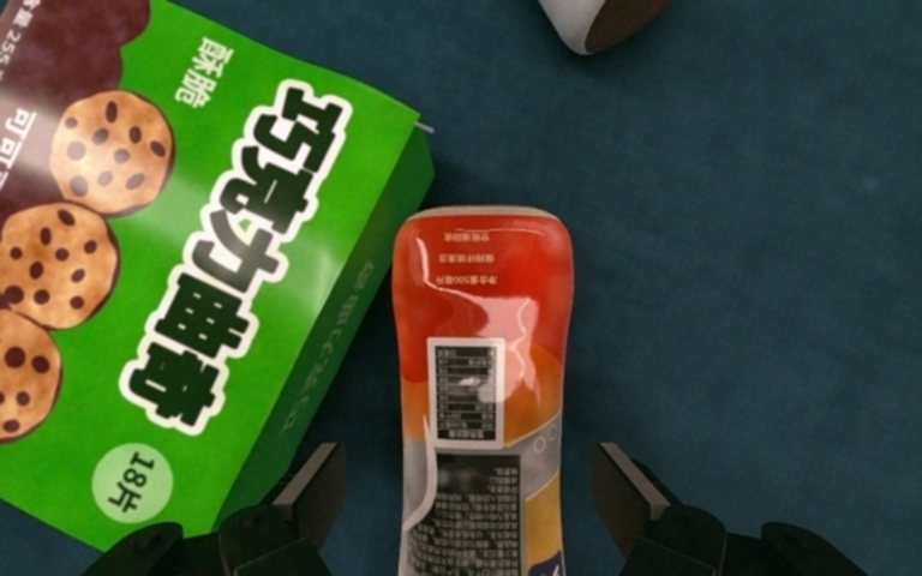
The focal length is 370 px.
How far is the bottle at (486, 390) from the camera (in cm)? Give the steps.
Real span ≈ 5.1 cm
Edge pixels: (400, 390), (563, 390)
Span in the image = 563 − 400 = 163 px
Distance = focal length × real span / span in the image = 370 × 5.1 / 163 = 11.6 cm
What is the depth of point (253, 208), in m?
0.115
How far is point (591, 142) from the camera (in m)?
0.171
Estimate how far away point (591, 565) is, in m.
0.163
